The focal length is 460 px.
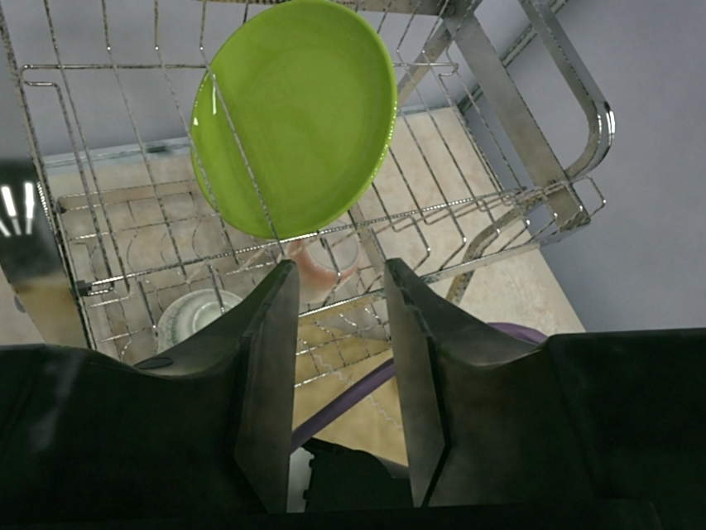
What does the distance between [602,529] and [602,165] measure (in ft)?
3.06

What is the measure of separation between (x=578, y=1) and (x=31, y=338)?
3.128 ft

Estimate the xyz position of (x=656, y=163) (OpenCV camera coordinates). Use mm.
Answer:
(495, -166, 760)

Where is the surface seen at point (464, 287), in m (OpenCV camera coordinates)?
(0.129, 0.026, 0.537)

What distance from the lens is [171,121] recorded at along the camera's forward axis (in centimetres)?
65.4

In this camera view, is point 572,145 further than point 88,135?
Yes

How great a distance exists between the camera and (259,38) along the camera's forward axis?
0.31m

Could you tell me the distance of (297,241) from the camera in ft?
1.73

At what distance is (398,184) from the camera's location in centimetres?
81.4

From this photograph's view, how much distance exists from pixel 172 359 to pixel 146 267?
1.823 ft

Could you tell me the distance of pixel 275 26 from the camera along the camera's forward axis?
0.30m

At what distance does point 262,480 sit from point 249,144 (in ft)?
0.87

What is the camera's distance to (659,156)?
755 mm

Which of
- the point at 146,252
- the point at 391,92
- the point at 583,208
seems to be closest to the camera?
the point at 391,92

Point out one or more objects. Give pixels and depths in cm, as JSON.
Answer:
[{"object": "silver dish rack", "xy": [61, 312], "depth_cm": 21.4}]

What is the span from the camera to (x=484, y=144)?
1.02m

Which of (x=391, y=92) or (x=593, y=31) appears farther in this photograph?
(x=593, y=31)

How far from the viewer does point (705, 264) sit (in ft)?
2.44
